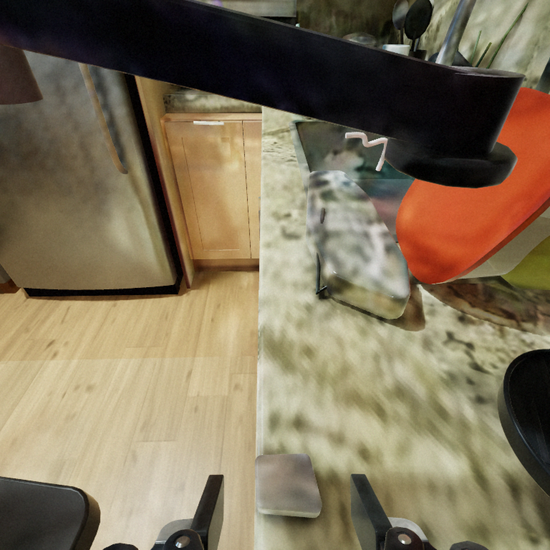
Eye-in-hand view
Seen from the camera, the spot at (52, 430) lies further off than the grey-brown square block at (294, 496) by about 85.6 cm.
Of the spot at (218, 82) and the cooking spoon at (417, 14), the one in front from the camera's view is the spot at (218, 82).
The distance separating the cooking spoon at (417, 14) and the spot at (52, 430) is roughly 180.6 cm.
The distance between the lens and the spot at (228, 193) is 135.1 cm.
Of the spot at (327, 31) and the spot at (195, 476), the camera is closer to the spot at (195, 476).
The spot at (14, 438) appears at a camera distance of 100.3 cm.
